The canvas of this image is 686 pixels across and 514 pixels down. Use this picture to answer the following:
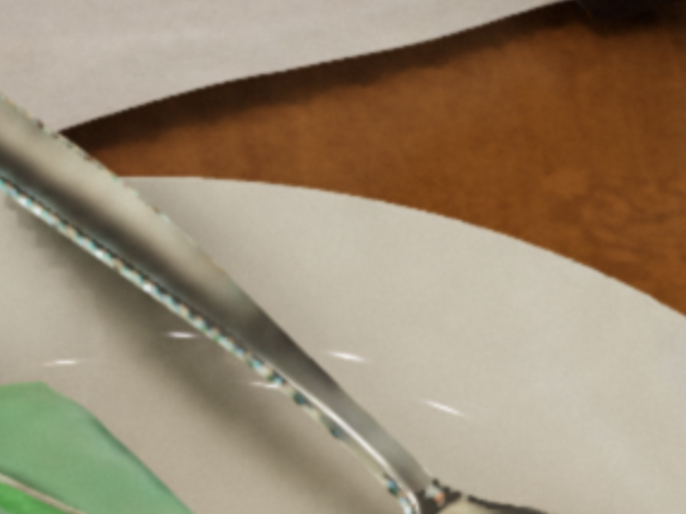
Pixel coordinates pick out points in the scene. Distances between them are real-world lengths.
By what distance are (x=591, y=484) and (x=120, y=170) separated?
0.377ft

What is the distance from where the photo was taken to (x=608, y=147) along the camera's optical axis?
76.4cm

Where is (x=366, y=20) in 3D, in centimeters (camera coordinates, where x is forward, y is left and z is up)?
(78.1, -0.4, 4.1)

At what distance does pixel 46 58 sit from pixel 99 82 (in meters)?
0.014

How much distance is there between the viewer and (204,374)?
69.1 cm

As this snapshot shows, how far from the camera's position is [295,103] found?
76.7 cm

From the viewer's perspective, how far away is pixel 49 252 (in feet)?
2.272

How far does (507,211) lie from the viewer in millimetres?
747

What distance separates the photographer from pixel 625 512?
67.1 cm

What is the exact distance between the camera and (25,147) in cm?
69.6

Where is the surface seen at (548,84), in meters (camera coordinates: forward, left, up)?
(0.777, -0.036, 0.030)

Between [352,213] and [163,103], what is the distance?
78 millimetres

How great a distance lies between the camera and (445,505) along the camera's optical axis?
0.649m

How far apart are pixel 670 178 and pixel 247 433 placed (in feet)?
0.359

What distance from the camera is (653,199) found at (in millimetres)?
753

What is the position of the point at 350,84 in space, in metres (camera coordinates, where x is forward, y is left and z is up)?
(0.773, -0.001, 0.030)
